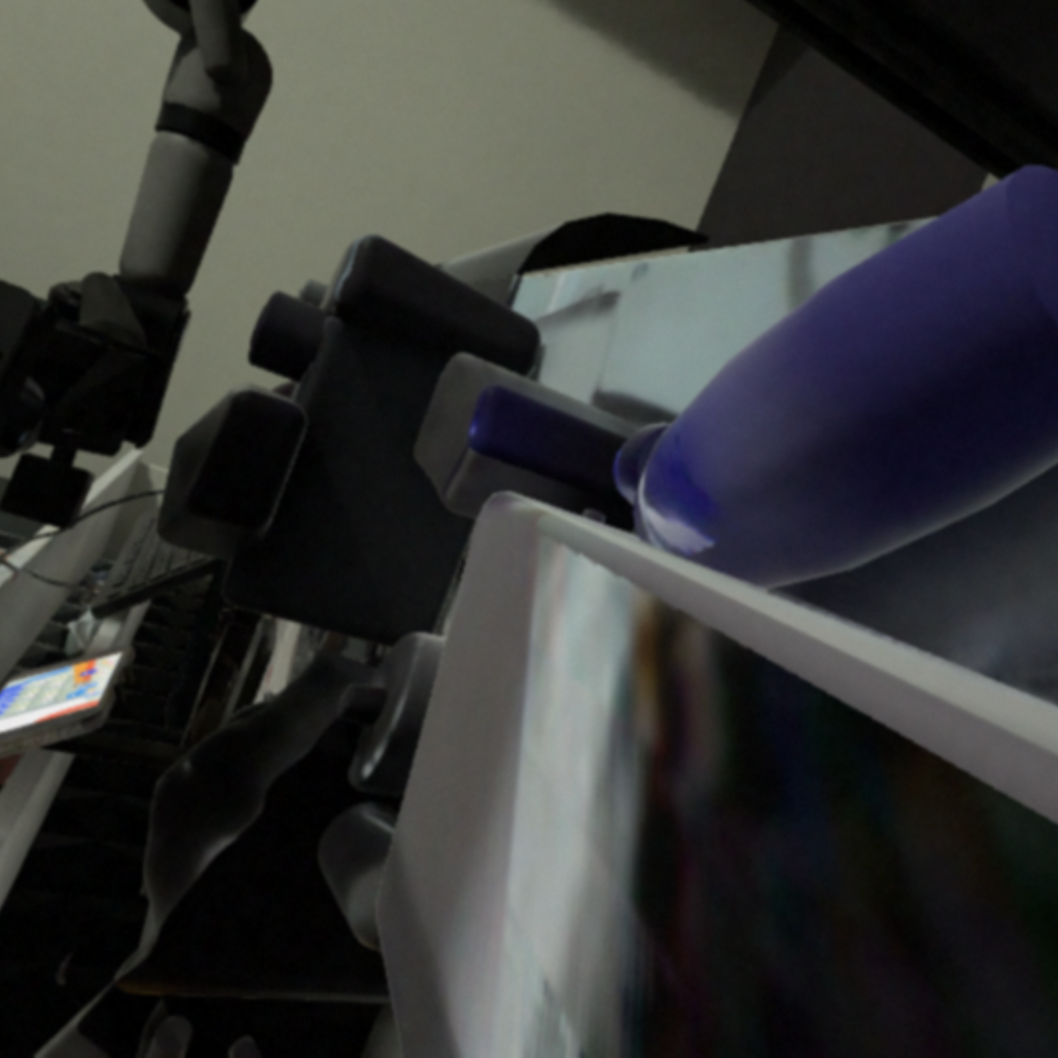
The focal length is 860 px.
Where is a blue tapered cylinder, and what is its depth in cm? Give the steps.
Position in the image: (842, 428)
Edge pixels: (829, 281), (966, 514)
Apparent size = sqrt((966 - 829)^2 + (514 - 281)^2) = 270 px
Actual size ≈ 2.4 cm
Distance = focal length * actual size / apparent size = 860 * 2.4 / 270 = 7.6 cm
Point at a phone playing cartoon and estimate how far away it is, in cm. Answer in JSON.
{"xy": [46, 695], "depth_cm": 54.1}
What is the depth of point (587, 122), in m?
2.03
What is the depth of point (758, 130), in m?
2.05
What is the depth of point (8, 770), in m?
0.58
